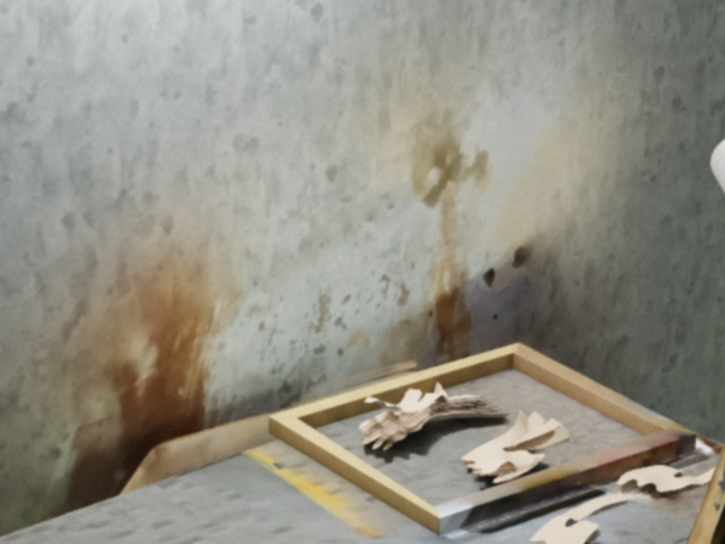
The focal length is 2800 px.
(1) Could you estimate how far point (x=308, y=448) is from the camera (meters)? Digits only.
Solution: 4.03
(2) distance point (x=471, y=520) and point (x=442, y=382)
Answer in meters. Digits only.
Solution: 0.47
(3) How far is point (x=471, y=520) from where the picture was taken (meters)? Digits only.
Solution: 3.85
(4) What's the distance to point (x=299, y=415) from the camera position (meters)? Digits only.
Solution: 4.10
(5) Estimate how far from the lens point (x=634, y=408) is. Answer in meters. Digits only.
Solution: 4.19
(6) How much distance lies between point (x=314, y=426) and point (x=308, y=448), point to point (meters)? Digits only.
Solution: 0.10
